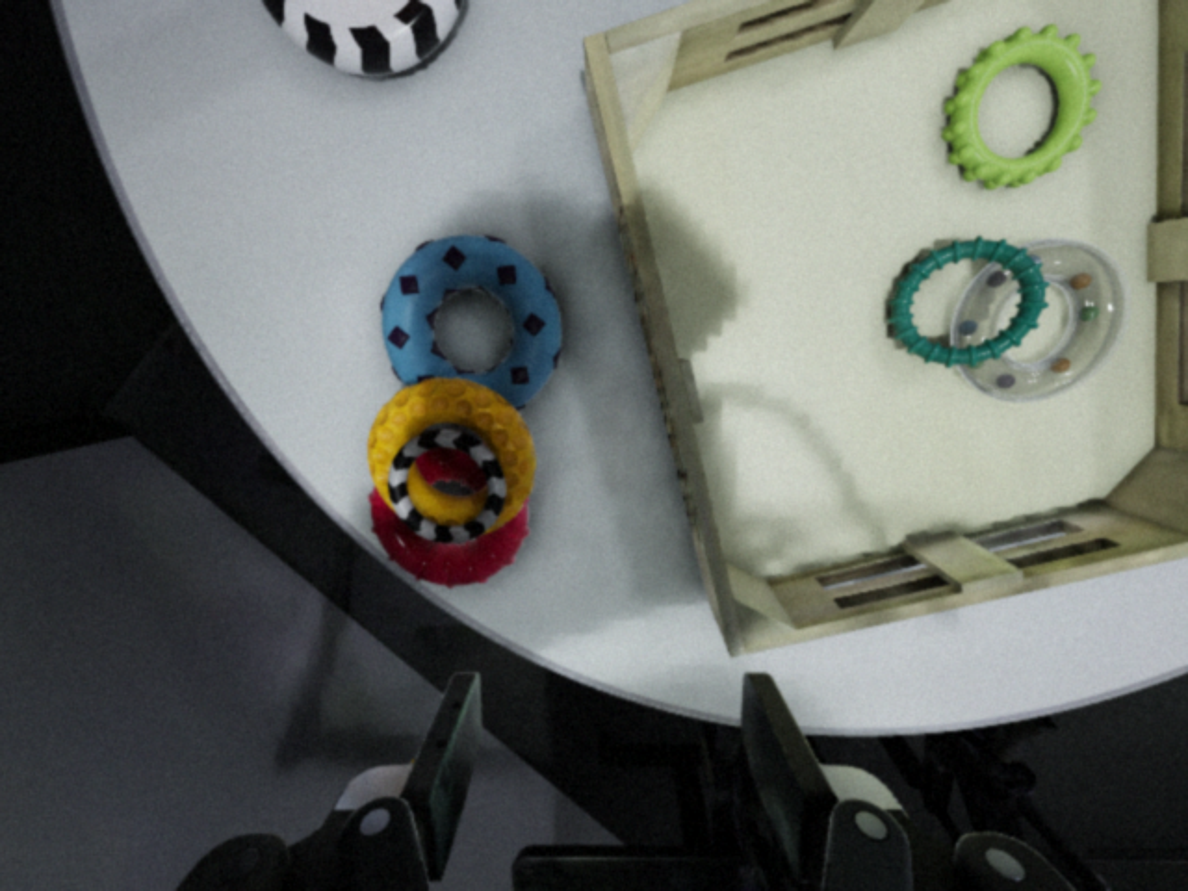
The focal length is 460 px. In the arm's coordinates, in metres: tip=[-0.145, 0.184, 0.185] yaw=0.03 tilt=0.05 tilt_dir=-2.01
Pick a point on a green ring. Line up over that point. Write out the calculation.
Green ring: at (1034, 301)
Where the gripper would land: (606, 495)
Gap right in the picture ≈ 0.201 m
Gap up in the picture ≈ 0.114 m
Picture right, in the arm's axes = (cos(yaw), sin(yaw)) = (cos(0.03), sin(0.03)) = (1.000, 0.030)
Picture up, in the arm's axes = (-sin(yaw), cos(yaw)) = (-0.030, 1.000)
Move = gap right × picture right + gap up × picture up = 0.201 × (1.000, 0.030) + 0.114 × (-0.030, 1.000) = (0.198, 0.120) m
New position = tip + move = (-0.145, 0.184) + (0.198, 0.120) = (0.053, 0.304) m
Distance to move = √(0.198² + 0.120²) = 0.232 m
Lined up already (within 0.02 m)? 0.232 ≥ 0.02, so no
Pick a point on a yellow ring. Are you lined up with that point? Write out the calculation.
Yellow ring: at (431, 400)
Where the gripper would land: (606, 495)
Gap right in the picture ≈ -0.086 m
Gap up in the picture ≈ 0.067 m
Picture right, in the arm's axes = (cos(yaw), sin(yaw)) = (cos(0.03), sin(0.03)) = (1.000, 0.030)
Picture up, in the arm's axes = (-sin(yaw), cos(yaw)) = (-0.030, 1.000)
Move = gap right × picture right + gap up × picture up = -0.086 × (1.000, 0.030) + 0.067 × (-0.030, 1.000) = (-0.088, 0.064) m
New position = tip + move = (-0.145, 0.184) + (-0.088, 0.064) = (-0.233, 0.248) m
Distance to move = √((-0.088)² + 0.064²) = 0.109 m
Lined up (within 0.02 m)? 0.109 ≥ 0.02, so no
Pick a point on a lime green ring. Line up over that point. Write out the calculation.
Lime green ring: at (1045, 160)
Where the gripper would land: (606, 495)
Gap right in the picture ≈ 0.213 m
Gap up in the picture ≈ 0.182 m
Picture right, in the arm's axes = (cos(yaw), sin(yaw)) = (cos(0.03), sin(0.03)) = (1.000, 0.030)
Picture up, in the arm's axes = (-sin(yaw), cos(yaw)) = (-0.030, 1.000)
Move = gap right × picture right + gap up × picture up = 0.213 × (1.000, 0.030) + 0.182 × (-0.030, 1.000) = (0.208, 0.188) m
New position = tip + move = (-0.145, 0.184) + (0.208, 0.188) = (0.063, 0.372) m
Distance to move = √(0.208² + 0.188²) = 0.280 m
Lined up already (within 0.02 m)? 0.280 ≥ 0.02, so no
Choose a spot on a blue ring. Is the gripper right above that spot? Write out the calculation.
Blue ring: at (463, 255)
Where the gripper would land: (606, 495)
Gap right in the picture ≈ -0.073 m
Gap up in the picture ≈ 0.136 m
Picture right, in the arm's axes = (cos(yaw), sin(yaw)) = (cos(0.03), sin(0.03)) = (1.000, 0.030)
Picture up, in the arm's axes = (-sin(yaw), cos(yaw)) = (-0.030, 1.000)
Move = gap right × picture right + gap up × picture up = -0.073 × (1.000, 0.030) + 0.136 × (-0.030, 1.000) = (-0.077, 0.134) m
New position = tip + move = (-0.145, 0.184) + (-0.077, 0.134) = (-0.222, 0.318) m
Distance to move = √((-0.077)² + 0.134²) = 0.155 m
Lined up (within 0.02 m)? 0.155 ≥ 0.02, so no
